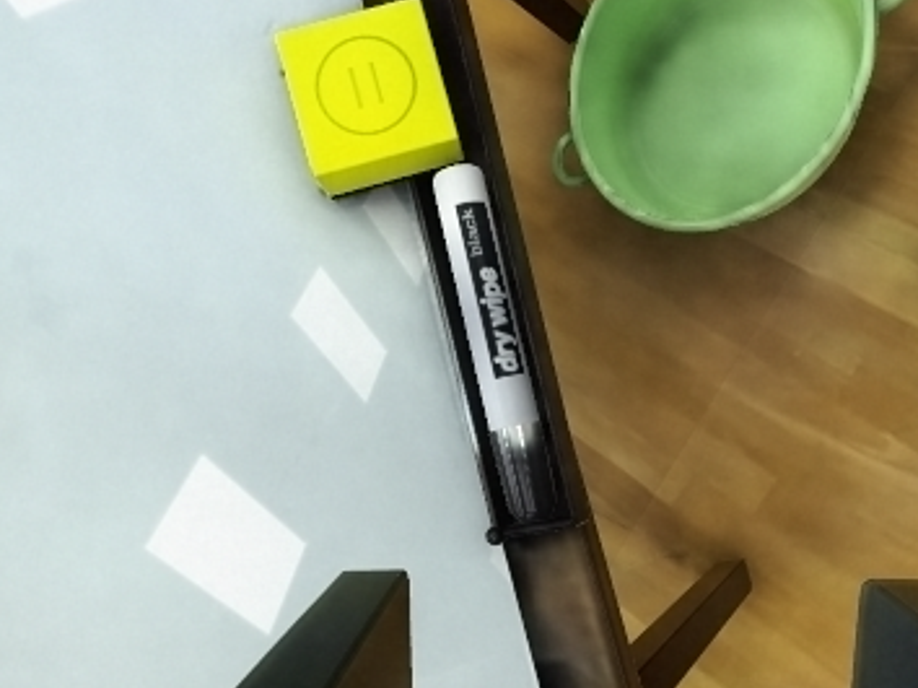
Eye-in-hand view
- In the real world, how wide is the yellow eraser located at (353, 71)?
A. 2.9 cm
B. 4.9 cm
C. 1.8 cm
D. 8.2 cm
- B.
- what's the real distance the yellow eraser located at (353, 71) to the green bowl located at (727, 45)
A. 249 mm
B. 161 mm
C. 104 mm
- A.
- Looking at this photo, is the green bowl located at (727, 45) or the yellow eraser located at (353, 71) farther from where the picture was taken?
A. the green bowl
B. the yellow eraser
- A.
